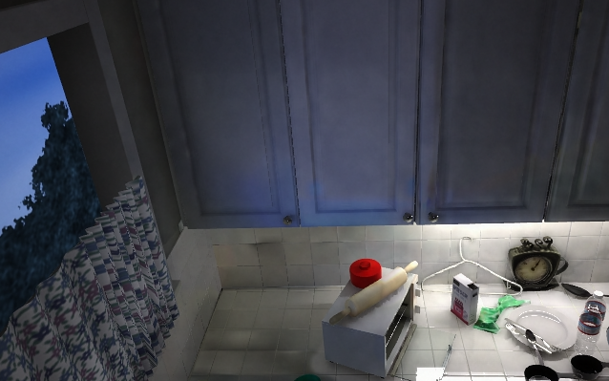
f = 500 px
Of the black measuring cup at (535, 375) and the table clock at (528, 273), is the latter farther from the camera? yes
In three-dimensional space, how far apart are the table clock at (528, 273) and the cabinet door at (373, 100)? [m] 1.02 m
The black measuring cup at (535, 375) is how far from the surface at (563, 192)? [m] 0.60 m
Tell me the distance between the camera and the cabinet door at (373, 100). [m] 1.41 m
what is distance of the surface at (304, 10) to the camera
[m] 1.32 m
Camera distance of the surface at (319, 50)? [m] 1.36 m
